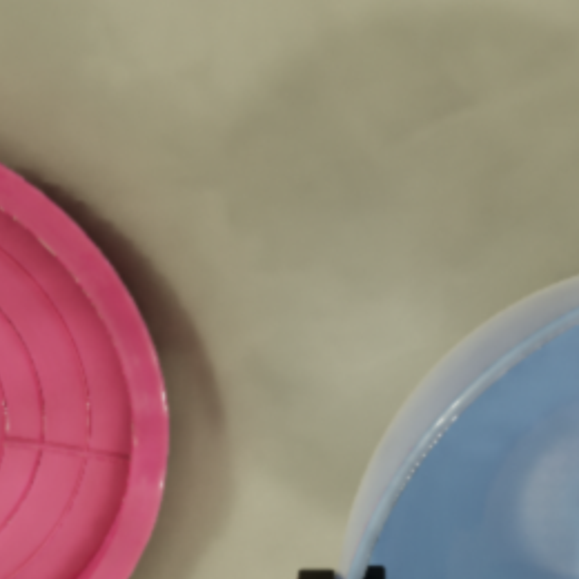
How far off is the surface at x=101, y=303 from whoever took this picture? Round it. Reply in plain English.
The image puts the surface at x=101, y=303 at a depth of 25 centimeters.

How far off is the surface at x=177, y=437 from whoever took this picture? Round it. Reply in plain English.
The image puts the surface at x=177, y=437 at a depth of 28 centimeters.

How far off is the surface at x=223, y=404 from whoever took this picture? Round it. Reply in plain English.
The image puts the surface at x=223, y=404 at a depth of 28 centimeters.

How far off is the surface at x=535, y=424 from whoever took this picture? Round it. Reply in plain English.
The image puts the surface at x=535, y=424 at a depth of 23 centimeters.

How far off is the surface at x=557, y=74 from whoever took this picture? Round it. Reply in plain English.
The image puts the surface at x=557, y=74 at a depth of 27 centimeters.

